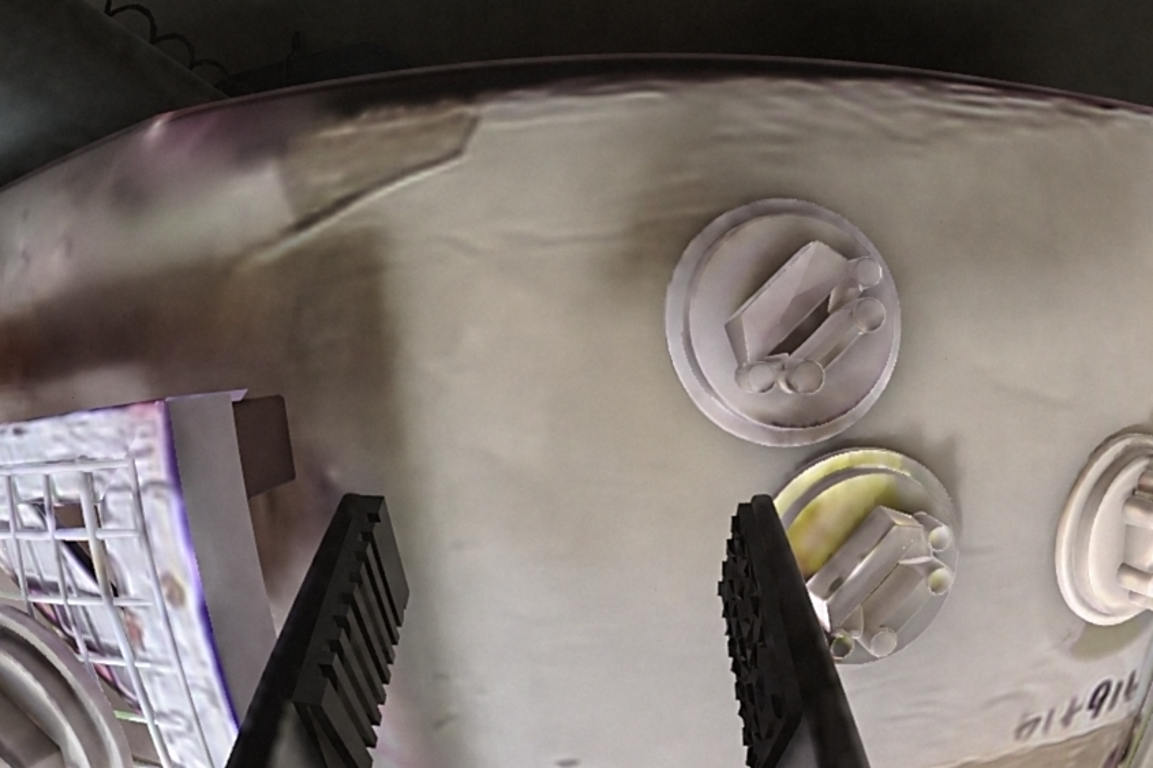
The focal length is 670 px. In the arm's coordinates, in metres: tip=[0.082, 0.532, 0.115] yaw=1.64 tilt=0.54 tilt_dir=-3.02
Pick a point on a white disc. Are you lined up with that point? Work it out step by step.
White disc: at (1114, 546)
Where the gripper would land: (575, 474)
Error right in the image ≈ 0.173 m
Error up in the image ≈ -0.028 m
Image right, in the arm's axes = (cos(yaw), sin(yaw)) = (cos(1.64), sin(1.64)) = (-0.069, 0.998)
Image up, in the arm's axes = (-sin(yaw), cos(yaw)) = (-0.998, -0.069)
Move = error right × image right + error up × image up = 0.173 × (-0.069, 0.998) + (-0.028) × (-0.998, -0.069) = (0.016, 0.175) m
New position = tip + move = (0.082, 0.532) + (0.016, 0.175) = (0.098, 0.707) m
Distance to move = √(0.016² + 0.175²) = 0.176 m
Lined up (within 0.02 m)? 0.176 ≥ 0.02, so no
